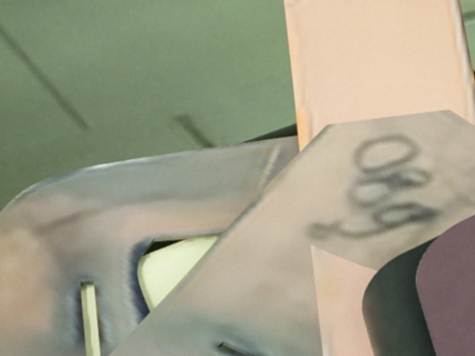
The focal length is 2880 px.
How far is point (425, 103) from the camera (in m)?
0.470
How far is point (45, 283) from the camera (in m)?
0.434
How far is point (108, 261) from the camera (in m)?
0.439
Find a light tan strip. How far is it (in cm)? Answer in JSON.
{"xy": [344, 35], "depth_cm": 48.2}
